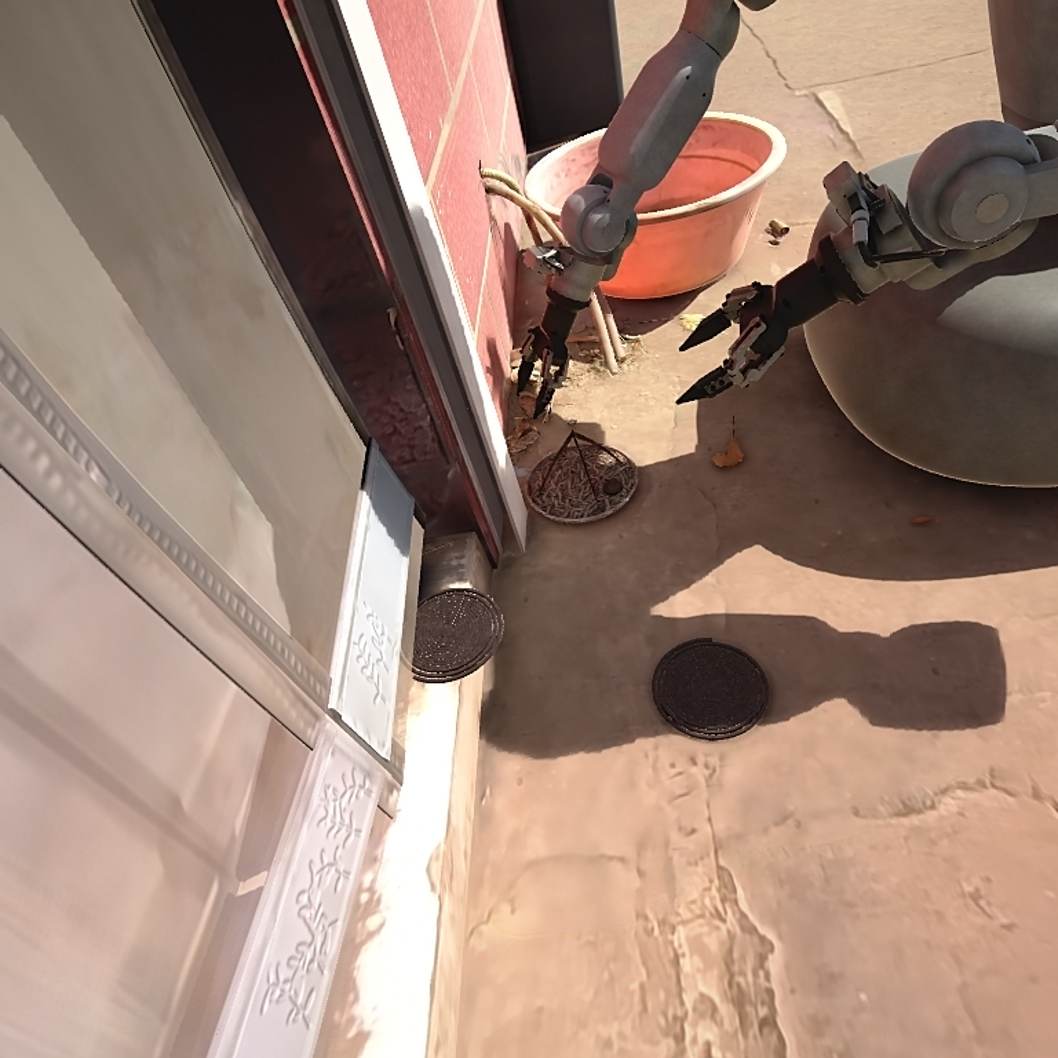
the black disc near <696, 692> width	4.8 in
